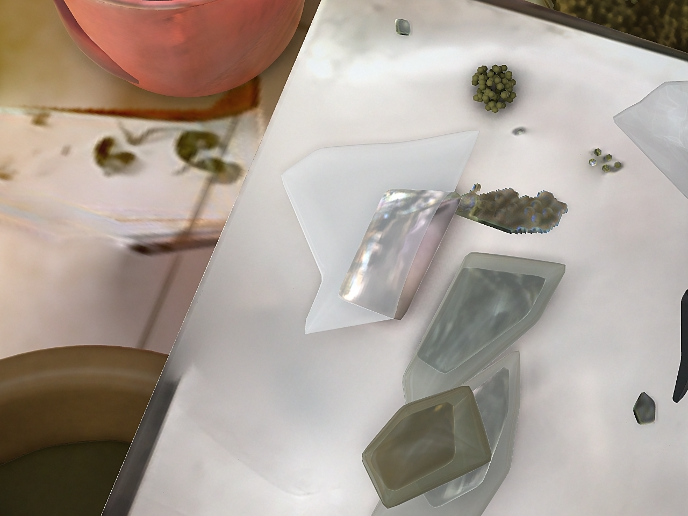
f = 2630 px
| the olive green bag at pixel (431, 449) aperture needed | 0.05 m |
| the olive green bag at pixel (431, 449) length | 0.08 m |
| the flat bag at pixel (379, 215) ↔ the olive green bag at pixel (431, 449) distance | 0.17 m |
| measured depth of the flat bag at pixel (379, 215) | 1.66 m |
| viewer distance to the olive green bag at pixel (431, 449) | 1.57 m |
